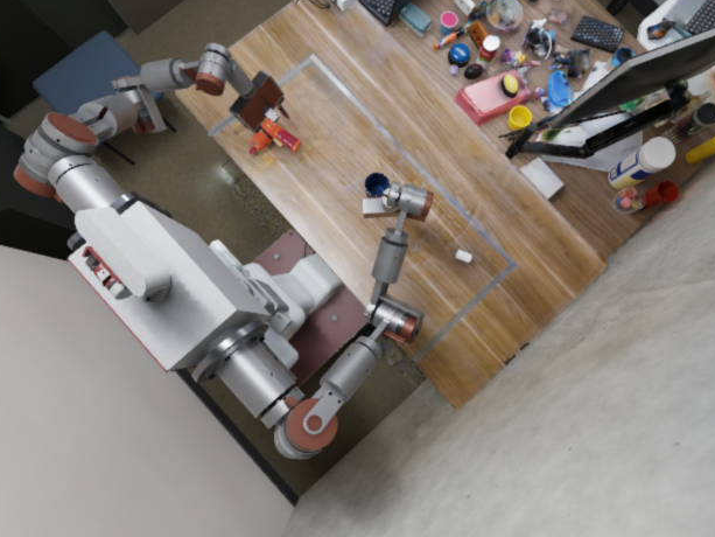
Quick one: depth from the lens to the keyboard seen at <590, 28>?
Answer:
roughly 1.58 m
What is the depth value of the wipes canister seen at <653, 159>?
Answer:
roughly 1.28 m
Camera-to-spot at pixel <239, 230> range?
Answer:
roughly 2.34 m
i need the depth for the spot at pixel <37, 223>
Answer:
roughly 1.83 m
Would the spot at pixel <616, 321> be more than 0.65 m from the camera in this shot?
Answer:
yes
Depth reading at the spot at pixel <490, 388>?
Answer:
roughly 1.26 m
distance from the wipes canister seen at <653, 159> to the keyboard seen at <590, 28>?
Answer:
roughly 0.66 m
